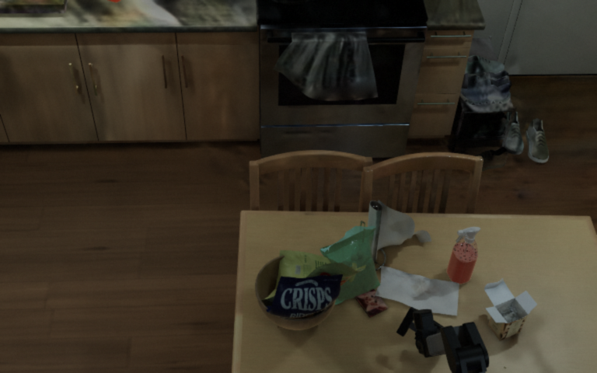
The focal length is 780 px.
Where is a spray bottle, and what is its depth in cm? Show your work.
Pixel: (459, 256)
Edge pixels: (450, 256), (475, 264)
Size in the image = sqrt((475 - 450)**2 + (264 - 256)**2) = 26 px
True size ~ 8.7 cm
Distance = focal length * true size / size in the image = 780 * 8.7 / 26 = 261.0 cm
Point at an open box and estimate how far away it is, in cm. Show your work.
Pixel: (496, 297)
Edge pixels: (489, 283), (522, 327)
Size in the image = sqrt((522 - 489)**2 + (327 - 283)**2) = 55 px
True size ~ 18.0 cm
Distance = focal length * true size / size in the image = 780 * 18.0 / 55 = 255.3 cm
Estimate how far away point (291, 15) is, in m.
3.461
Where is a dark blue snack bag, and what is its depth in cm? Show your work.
Pixel: (305, 298)
Edge pixels: (274, 298), (338, 296)
Size in the image = sqrt((338 - 274)**2 + (298 - 296)**2) = 64 px
True size ~ 19.9 cm
Distance = focal length * true size / size in the image = 780 * 19.9 / 64 = 242.5 cm
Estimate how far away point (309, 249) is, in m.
2.746
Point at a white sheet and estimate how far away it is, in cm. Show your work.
Pixel: (447, 293)
Edge pixels: (380, 283), (457, 300)
Size in the image = sqrt((457 - 380)**2 + (300 - 283)**2) = 79 px
True size ~ 26.4 cm
Distance = focal length * true size / size in the image = 780 * 26.4 / 79 = 260.7 cm
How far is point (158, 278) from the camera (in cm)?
357.3
